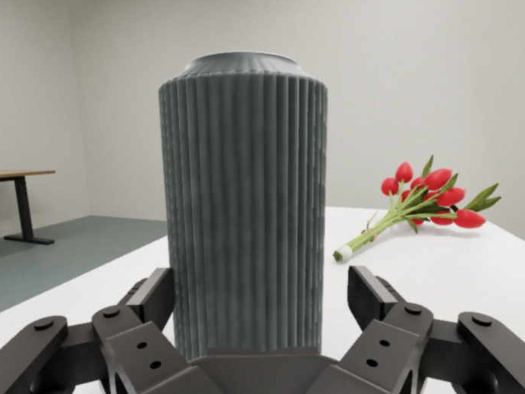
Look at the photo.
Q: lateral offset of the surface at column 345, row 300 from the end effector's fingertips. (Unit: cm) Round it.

9 right

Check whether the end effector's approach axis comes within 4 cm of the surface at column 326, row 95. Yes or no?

No.

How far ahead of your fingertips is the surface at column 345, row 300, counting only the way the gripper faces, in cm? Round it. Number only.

14

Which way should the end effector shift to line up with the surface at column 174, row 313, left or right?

left

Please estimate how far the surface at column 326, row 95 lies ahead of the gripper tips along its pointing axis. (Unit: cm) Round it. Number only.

2

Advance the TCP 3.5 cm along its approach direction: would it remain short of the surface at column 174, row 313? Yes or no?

No.

